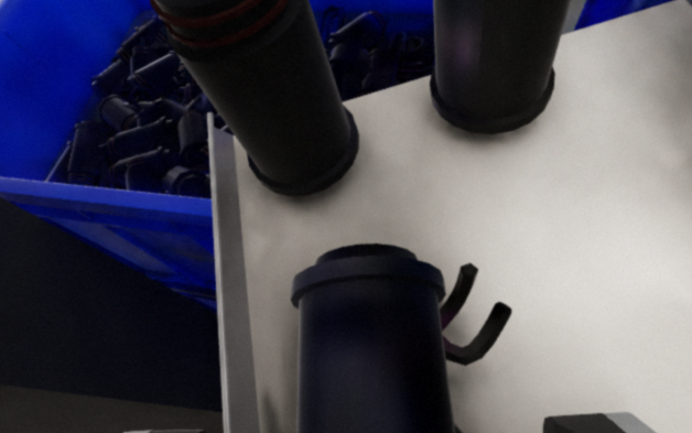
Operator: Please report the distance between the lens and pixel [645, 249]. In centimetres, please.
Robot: 14.1 cm
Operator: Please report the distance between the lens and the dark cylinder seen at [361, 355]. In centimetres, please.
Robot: 10.5 cm
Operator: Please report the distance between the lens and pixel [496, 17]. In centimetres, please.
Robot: 12.2 cm
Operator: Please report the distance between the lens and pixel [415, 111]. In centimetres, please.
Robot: 18.5 cm
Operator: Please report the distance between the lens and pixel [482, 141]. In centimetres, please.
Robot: 17.2 cm
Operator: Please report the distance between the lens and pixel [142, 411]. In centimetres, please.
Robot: 48.3 cm
